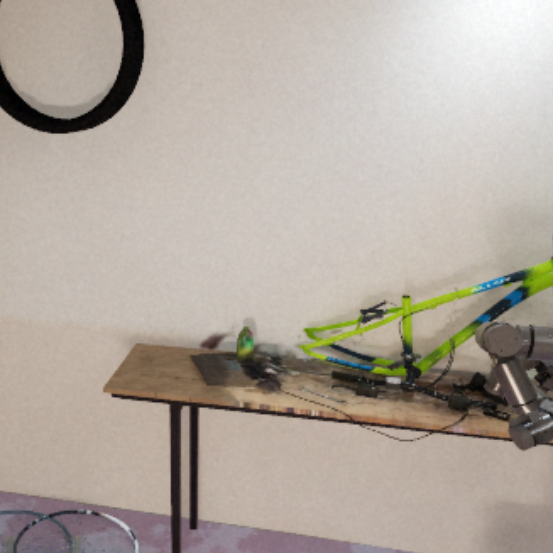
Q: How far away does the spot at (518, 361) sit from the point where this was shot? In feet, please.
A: 5.6 ft.
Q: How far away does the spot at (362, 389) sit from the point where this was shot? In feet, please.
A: 7.3 ft.
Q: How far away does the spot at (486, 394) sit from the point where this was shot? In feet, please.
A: 7.5 ft.
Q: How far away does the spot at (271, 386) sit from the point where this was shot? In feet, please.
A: 7.3 ft.
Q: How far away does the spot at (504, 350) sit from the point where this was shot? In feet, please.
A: 5.2 ft.
